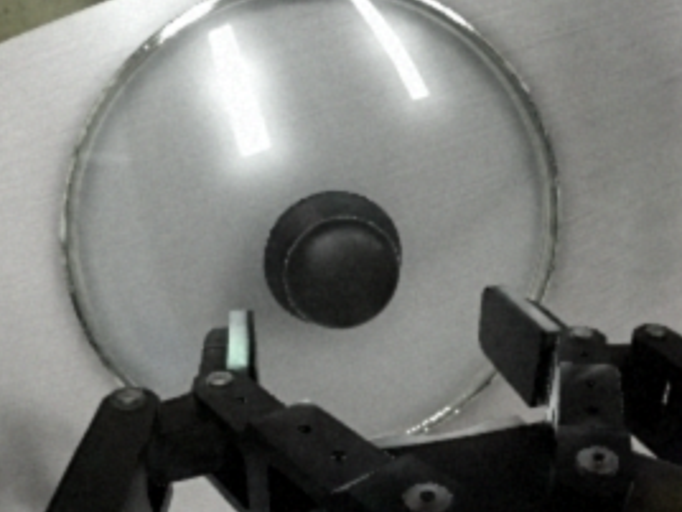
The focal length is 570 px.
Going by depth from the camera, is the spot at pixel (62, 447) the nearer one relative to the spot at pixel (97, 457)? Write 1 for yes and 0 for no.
0
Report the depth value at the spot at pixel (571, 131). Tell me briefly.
The depth of the spot at pixel (571, 131) is 28.2 centimeters.
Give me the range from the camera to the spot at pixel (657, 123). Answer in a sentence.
The distance from the camera to the spot at pixel (657, 123) comes out to 29.3 centimeters.
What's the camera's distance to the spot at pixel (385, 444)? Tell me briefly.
The depth of the spot at pixel (385, 444) is 9.7 centimeters.
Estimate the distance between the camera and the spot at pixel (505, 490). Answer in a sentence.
The spot at pixel (505, 490) lies at roughly 8.3 centimeters from the camera.
